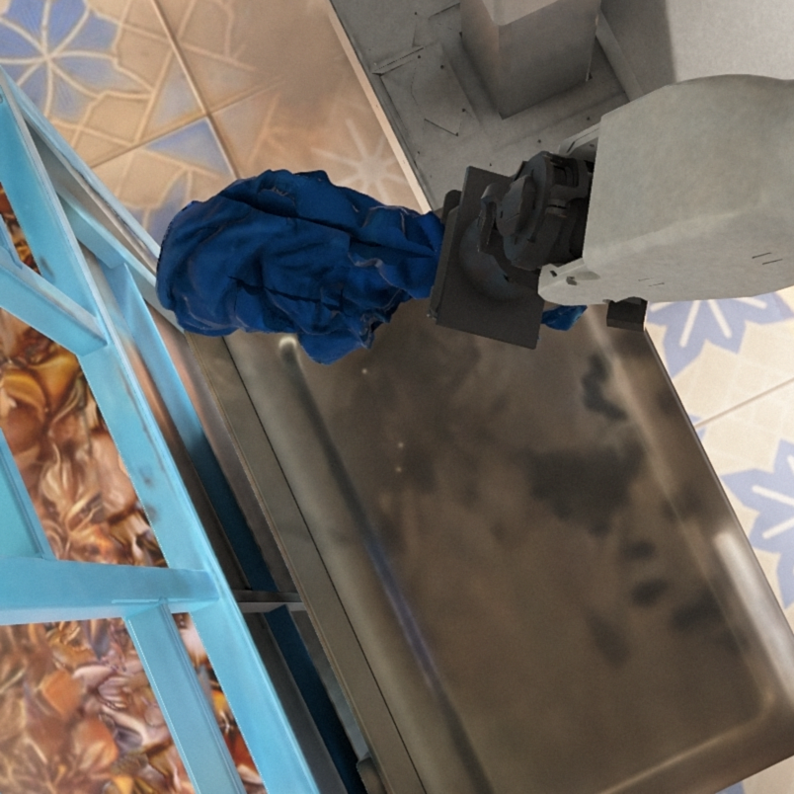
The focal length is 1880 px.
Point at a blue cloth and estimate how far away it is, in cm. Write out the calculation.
Position in the image: (316, 269)
Opposite edges: (281, 332), (320, 169)
Span in the image = √((320 - 281)² + (332 - 169)²) = 168 px
True span ≈ 11.1 cm
Depth = focal length × true span / span in the image = 1880 × 11.1 / 168 = 124.2 cm
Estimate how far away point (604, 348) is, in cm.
135.2
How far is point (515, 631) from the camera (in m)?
1.32
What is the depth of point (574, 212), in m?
1.03
